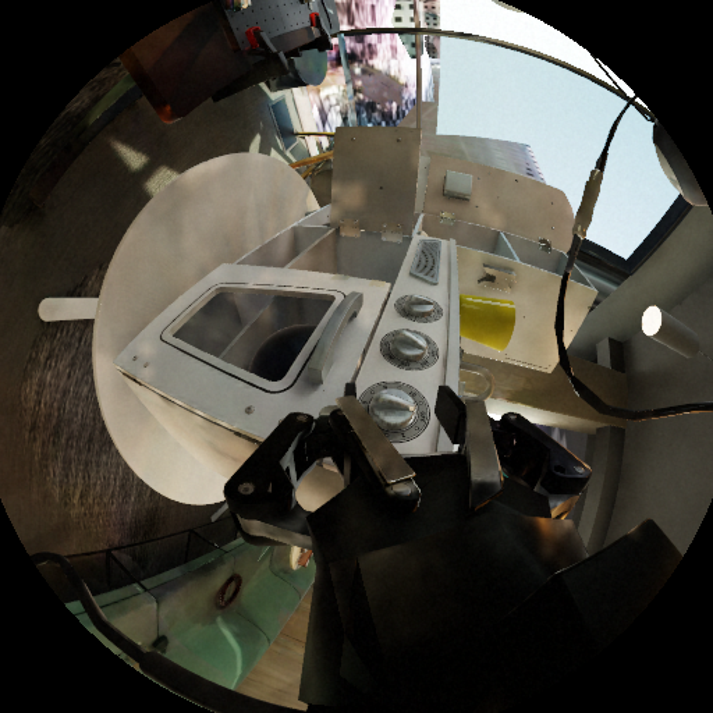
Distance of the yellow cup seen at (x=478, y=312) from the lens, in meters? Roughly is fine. Roughly 0.32 m from the viewpoint.
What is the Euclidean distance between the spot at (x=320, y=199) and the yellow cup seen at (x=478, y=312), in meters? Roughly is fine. I get 1.67 m.
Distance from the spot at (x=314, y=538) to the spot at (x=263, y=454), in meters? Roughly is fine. That's roughly 0.04 m.
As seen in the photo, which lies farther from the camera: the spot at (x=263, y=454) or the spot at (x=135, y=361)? The farther one is the spot at (x=135, y=361).
